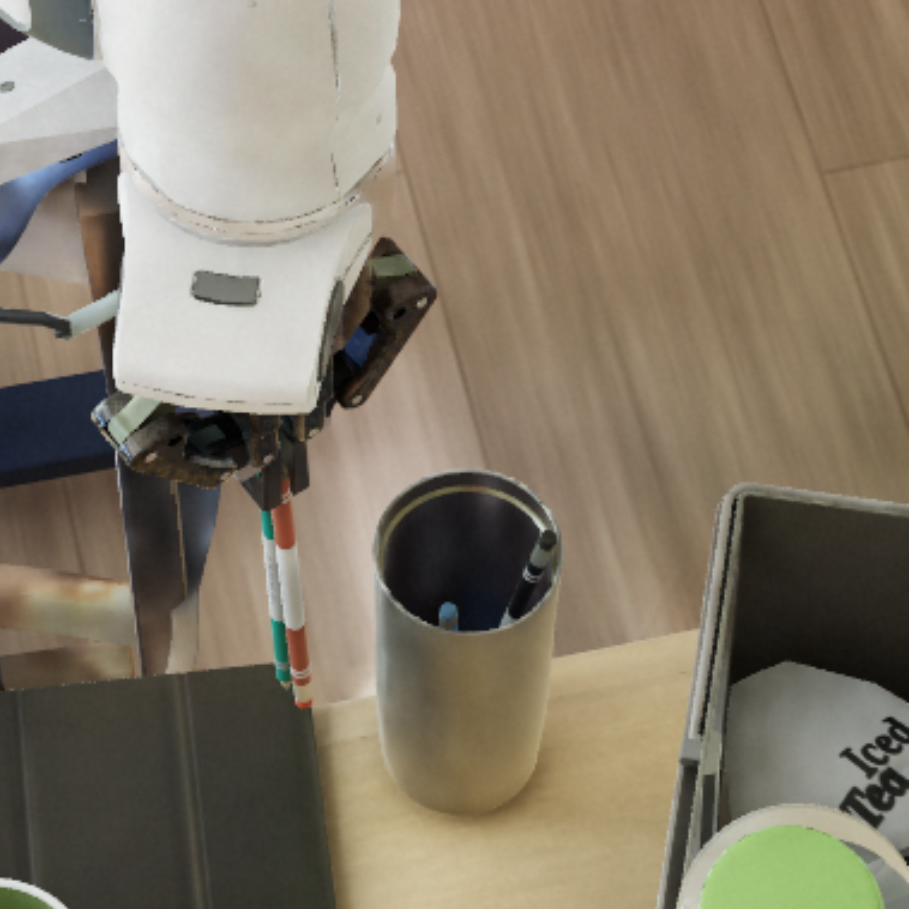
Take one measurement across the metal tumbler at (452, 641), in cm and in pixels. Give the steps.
Actual span ≈ 7.5 cm
Edges: (376, 641), (553, 641)
Span in pixels = 553 - 376 = 177 px
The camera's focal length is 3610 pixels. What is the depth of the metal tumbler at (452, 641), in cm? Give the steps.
Distance from the camera = focal length · actual span / span in pixels = 3610 · 7.5 / 177 = 153.0 cm
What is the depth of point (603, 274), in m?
2.691
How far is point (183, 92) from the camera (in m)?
1.060
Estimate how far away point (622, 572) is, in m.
2.569
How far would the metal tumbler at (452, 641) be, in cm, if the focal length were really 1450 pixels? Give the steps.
Distance from the camera = focal length · actual span / span in pixels = 1450 · 7.5 / 177 = 61.4 cm
